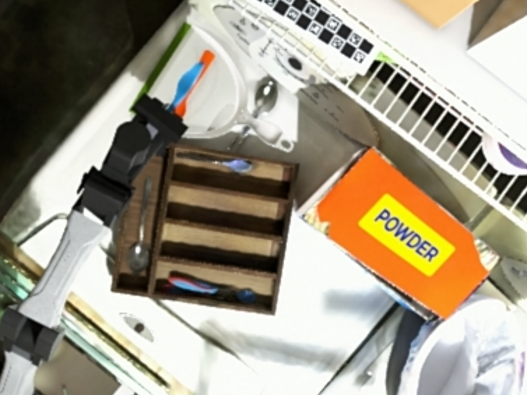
est. length of the detergent box at x=422, y=282 (m):
0.3
true distance the wooden utensil holder at x=185, y=236 to the detergent box at x=422, y=282 (m):
0.5
depth reading for the detergent box at x=422, y=282 (m):
1.5
